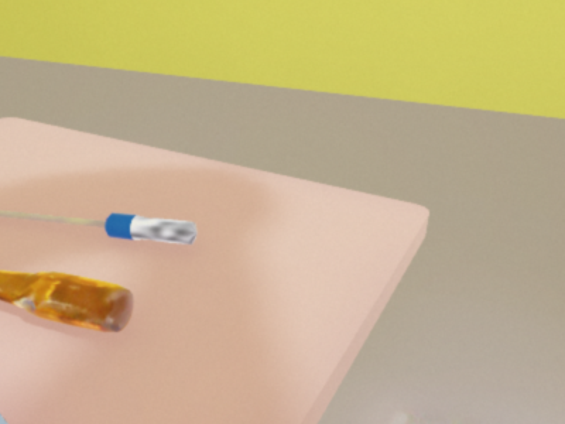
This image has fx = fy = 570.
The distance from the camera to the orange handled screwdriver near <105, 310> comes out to 10.2 in.
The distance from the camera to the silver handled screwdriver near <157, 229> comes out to 13.5 in.
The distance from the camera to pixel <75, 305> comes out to 10.4 in.
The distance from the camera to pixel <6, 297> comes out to 11.0 in.
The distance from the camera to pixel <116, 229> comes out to 13.7 in.
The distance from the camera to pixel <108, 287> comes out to 10.5 in.
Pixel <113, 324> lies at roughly 10.4 in from the camera.
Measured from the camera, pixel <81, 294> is 10.4 in away.
